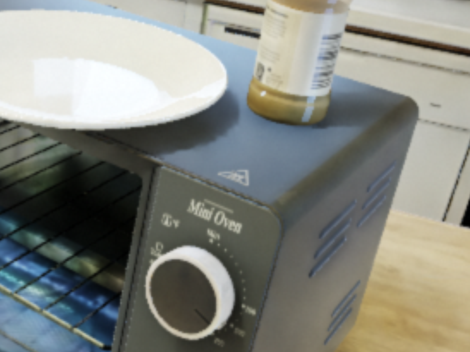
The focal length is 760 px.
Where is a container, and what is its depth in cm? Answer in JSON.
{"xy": [306, 55], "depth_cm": 40.1}
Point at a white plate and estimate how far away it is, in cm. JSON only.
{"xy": [114, 67], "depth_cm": 46.1}
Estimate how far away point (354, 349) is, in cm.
59.3
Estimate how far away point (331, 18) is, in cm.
39.3
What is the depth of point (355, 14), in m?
1.518
